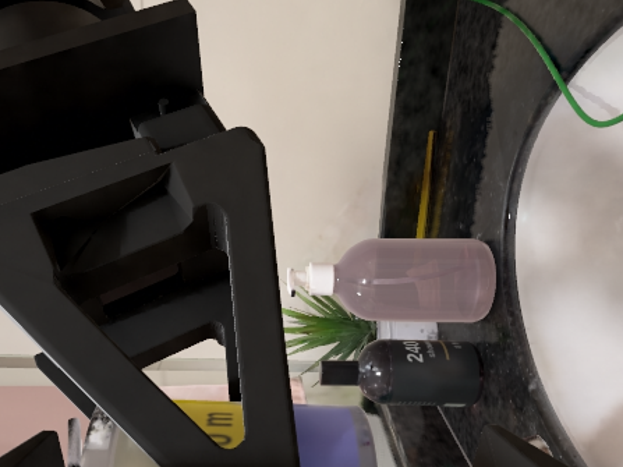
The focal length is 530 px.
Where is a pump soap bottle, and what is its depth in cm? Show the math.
Location: (395, 266)
Opposite edges: (334, 280), (496, 280)
Apparent size = 496 − 334 = 162 px
Physical size ≈ 13.2 cm
Depth = focal length × physical size ÷ apparent size = 530 × 13.2 ÷ 162 = 43.2 cm
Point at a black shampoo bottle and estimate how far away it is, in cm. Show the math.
Location: (389, 384)
Opposite edges: (361, 371), (485, 374)
Apparent size = √((485 − 361)² + (374 − 371)²) = 124 px
Physical size ≈ 10.6 cm
Depth = focal length × physical size ÷ apparent size = 530 × 10.6 ÷ 124 = 45.3 cm
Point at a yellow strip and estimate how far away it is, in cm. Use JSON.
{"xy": [429, 162], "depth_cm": 59.5}
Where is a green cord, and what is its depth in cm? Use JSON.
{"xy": [548, 63], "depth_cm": 36.0}
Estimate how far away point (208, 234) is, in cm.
11.9
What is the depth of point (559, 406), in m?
0.37
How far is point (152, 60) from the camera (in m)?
0.12
